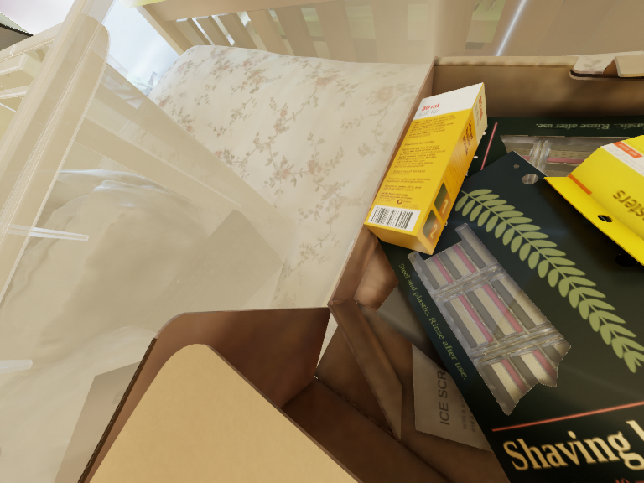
longest dimension the orange long carton at (442, 162)
Answer:
Approx. 139 mm.
Does the width of the orange long carton at (442, 162) exceed 30 mm?
Answer:
Yes.
Estimate the distance between the camera and the orange long carton at (442, 162).
Answer:
Approx. 161 mm.
